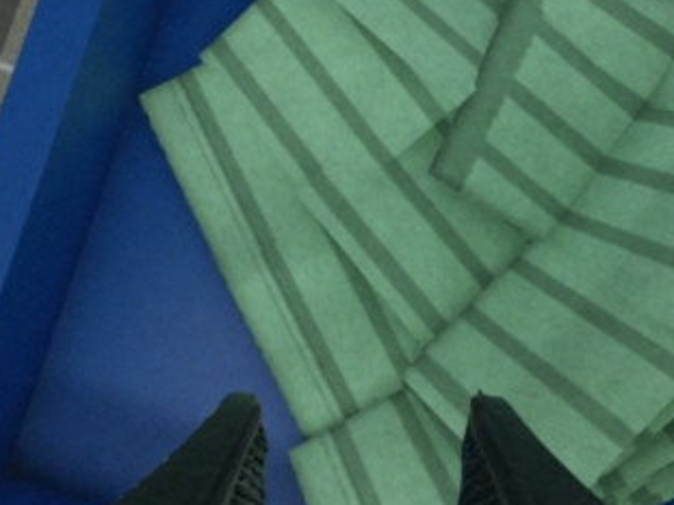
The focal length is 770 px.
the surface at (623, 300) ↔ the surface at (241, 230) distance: 15 cm.
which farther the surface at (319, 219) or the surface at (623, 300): The surface at (319, 219).
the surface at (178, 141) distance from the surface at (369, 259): 9 cm.
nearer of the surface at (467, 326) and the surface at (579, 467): The surface at (579, 467).
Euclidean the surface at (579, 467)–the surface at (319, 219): 13 cm.
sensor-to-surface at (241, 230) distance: 31 cm.
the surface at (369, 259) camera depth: 30 cm.
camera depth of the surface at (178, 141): 32 cm.
